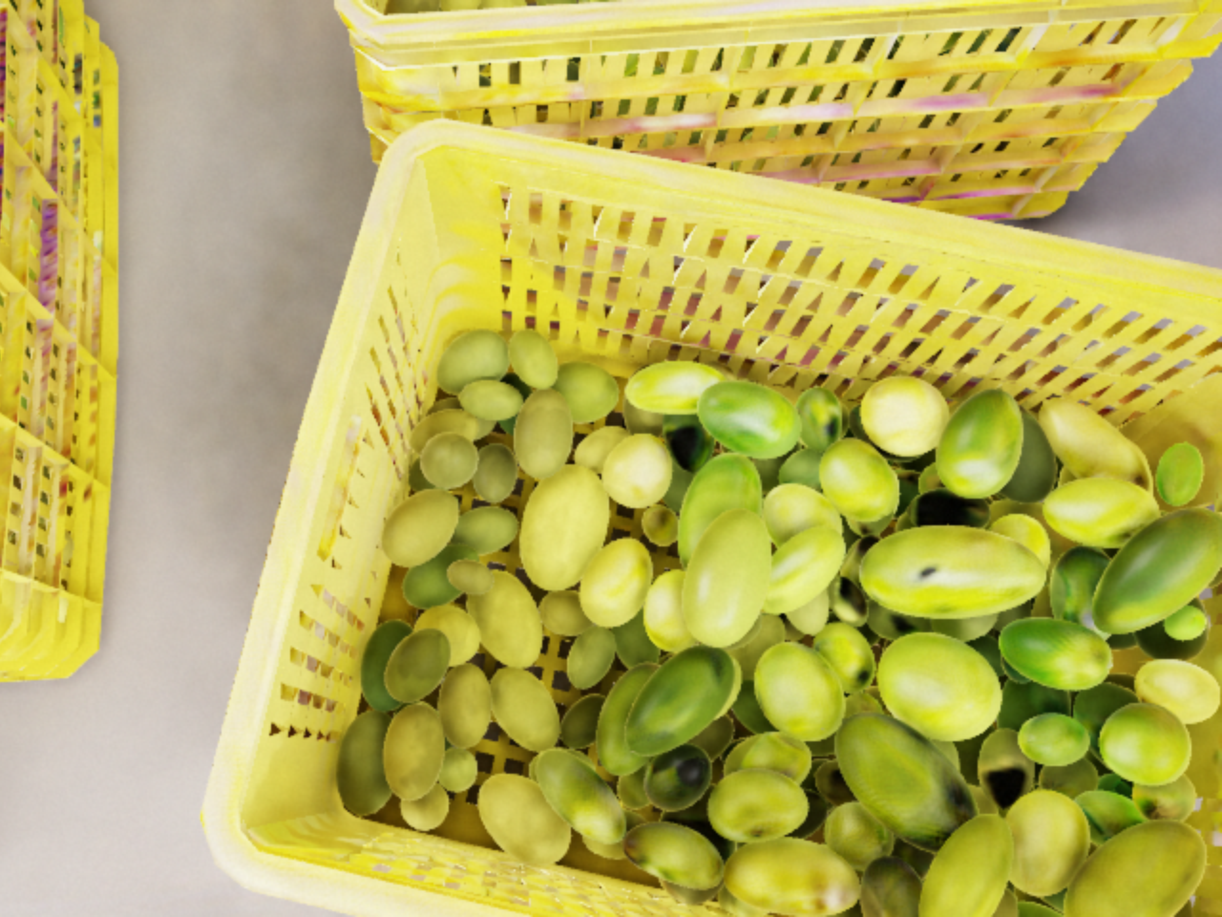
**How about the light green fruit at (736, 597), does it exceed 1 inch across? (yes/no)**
yes

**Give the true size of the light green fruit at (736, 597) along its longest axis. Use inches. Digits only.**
3.1

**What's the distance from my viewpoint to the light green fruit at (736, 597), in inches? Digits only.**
22.9

